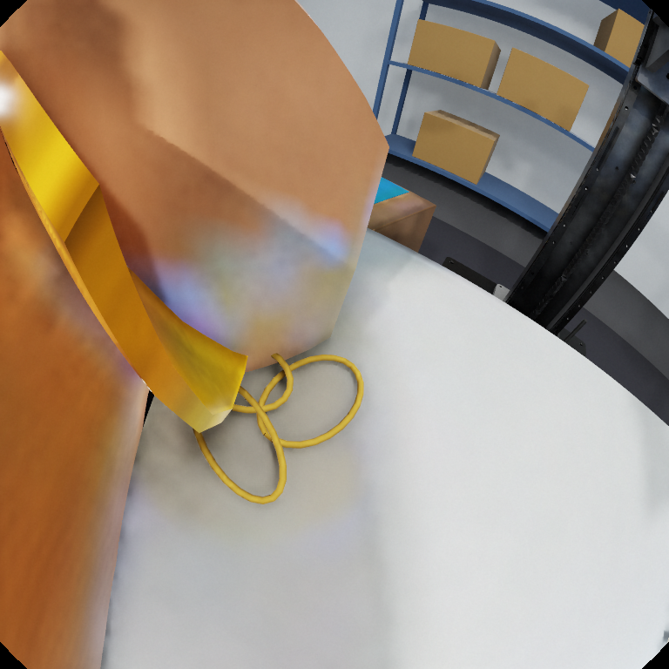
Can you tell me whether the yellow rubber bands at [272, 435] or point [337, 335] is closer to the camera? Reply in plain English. The yellow rubber bands at [272, 435], by the look of it.
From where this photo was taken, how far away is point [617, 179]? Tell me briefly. Around 324 mm.
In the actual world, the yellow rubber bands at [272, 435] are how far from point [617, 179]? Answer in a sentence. I get 618 mm.
